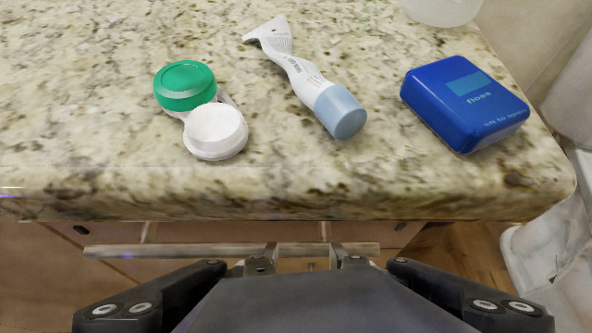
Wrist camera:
tool tip to the white tube @ 275,29 along axis: 1.7 centimetres
forward distance from the fingertips along the gripper's axis to the surface at 321,43: 2.2 centimetres
measured fingertip distance to the surface at 384,41: 15.8 centimetres
TCP aim correction toward the white tube @ 275,29: Left by 1.9 centimetres, then up by 15.0 centimetres
the surface at 352,253 left/right from fingers: Right by 3.4 centimetres
